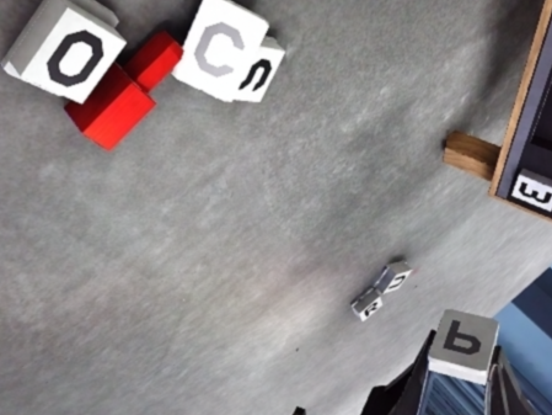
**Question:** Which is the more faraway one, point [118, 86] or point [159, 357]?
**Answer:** My answer is point [159, 357].

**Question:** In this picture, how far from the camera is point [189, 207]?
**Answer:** Roughly 268 mm.

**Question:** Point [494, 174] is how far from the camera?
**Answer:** Point [494, 174] sits about 355 mm away.

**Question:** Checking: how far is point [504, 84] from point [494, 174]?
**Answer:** Looks like 68 mm.

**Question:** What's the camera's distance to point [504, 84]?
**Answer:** Somewhere near 386 mm.

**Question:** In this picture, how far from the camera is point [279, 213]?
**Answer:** Approximately 320 mm.

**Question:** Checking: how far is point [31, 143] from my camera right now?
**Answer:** Estimated at 194 mm.

